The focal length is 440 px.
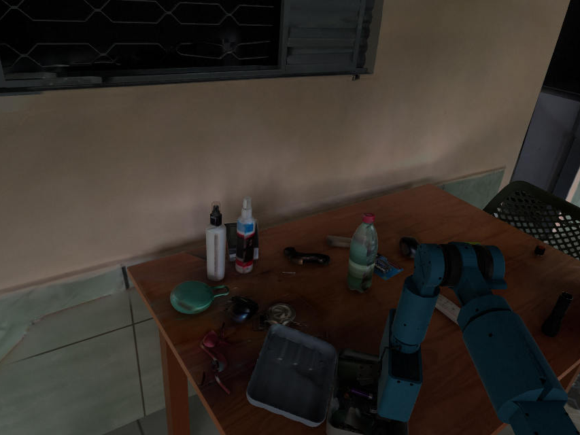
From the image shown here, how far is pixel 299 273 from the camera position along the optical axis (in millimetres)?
1176

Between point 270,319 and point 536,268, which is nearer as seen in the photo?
point 270,319

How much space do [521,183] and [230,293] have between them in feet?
4.038

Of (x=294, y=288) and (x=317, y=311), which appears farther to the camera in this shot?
(x=294, y=288)

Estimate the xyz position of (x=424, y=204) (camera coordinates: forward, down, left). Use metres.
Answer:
(1.594, -0.048, -0.490)

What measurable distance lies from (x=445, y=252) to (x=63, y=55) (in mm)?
1023

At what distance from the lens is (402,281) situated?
1.181m

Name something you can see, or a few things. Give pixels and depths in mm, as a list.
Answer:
- pink sunglasses [207,340]: 935 mm
- green oval disc [190,291]: 1016 mm
- green plastic bottle [364,263]: 1081 mm
- spray bottle [247,221]: 1078 mm

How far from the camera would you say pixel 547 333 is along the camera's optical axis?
103.5cm

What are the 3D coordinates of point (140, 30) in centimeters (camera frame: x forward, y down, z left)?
(115.6, -48.4, 38.7)

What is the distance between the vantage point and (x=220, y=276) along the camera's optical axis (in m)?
1.119

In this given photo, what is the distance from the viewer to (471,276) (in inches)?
20.95

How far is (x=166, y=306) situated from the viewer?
3.376 ft

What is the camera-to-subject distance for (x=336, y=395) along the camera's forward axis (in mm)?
845

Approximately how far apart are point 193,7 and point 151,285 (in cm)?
74.2

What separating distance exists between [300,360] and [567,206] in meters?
1.264

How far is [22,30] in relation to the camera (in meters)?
1.035

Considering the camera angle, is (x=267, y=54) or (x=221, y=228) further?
(x=267, y=54)
